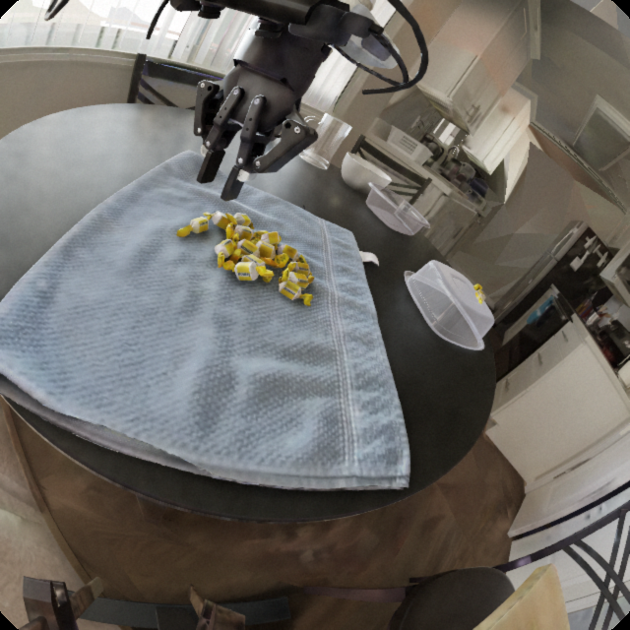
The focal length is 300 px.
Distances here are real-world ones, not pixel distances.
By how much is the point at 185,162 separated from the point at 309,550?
41.16 inches

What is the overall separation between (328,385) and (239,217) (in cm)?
20.8

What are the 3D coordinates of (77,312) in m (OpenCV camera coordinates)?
(-0.164, -0.002, 0.161)

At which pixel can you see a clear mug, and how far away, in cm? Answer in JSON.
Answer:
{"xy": [319, 153], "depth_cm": 77.4}

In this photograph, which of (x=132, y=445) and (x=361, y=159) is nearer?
(x=132, y=445)

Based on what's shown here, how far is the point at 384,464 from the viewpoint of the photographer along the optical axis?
204 millimetres

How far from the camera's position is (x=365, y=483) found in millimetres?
186

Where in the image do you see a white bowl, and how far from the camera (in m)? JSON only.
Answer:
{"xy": [362, 168], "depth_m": 0.737}

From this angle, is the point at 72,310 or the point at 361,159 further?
the point at 361,159

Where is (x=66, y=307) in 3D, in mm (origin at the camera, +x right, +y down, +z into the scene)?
(-173, -5, 157)

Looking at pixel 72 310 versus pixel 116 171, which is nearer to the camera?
pixel 72 310

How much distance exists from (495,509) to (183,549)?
60.86 inches

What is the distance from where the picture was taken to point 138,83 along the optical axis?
56.9 cm

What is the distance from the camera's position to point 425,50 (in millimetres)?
103

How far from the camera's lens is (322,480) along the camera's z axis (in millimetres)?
174

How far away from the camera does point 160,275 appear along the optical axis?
224 millimetres

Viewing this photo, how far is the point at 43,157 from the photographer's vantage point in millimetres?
249

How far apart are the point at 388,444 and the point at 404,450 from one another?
0.71 inches

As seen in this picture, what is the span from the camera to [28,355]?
11.6cm

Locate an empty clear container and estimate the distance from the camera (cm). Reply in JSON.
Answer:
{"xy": [378, 198], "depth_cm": 68.8}
